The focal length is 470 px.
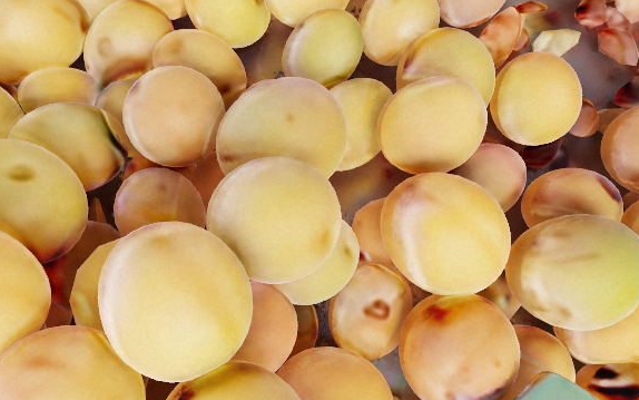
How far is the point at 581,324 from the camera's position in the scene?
162 mm

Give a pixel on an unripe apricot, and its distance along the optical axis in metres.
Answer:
(590, 251), 0.156 metres

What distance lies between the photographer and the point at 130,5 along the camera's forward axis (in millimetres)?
229

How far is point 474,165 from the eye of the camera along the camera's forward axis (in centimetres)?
19.2

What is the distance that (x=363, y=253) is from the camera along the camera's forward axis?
202 millimetres

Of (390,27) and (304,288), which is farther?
(390,27)

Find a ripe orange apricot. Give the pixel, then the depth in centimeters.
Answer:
[464, 360], 15.4 centimeters

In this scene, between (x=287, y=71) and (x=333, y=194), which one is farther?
(x=287, y=71)

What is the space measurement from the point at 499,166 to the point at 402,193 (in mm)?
49

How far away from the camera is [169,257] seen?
113 millimetres

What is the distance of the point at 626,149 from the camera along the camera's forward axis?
20.0cm

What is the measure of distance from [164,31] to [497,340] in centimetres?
20.5

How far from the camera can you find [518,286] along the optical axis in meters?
0.17

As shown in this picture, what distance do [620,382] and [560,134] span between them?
3.97 inches

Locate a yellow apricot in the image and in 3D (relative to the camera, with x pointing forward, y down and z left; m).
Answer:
(185, 116), at (0.183, -0.033, 0.053)

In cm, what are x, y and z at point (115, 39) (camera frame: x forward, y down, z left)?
(22.1, -7.6, 9.7)

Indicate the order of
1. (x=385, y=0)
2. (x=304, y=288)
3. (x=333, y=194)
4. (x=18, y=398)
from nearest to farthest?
(x=18, y=398) → (x=333, y=194) → (x=304, y=288) → (x=385, y=0)

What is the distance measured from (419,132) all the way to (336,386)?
94mm

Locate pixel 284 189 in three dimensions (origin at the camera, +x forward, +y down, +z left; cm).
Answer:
(13.6, -0.3, 1.0)

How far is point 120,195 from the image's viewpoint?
0.18m
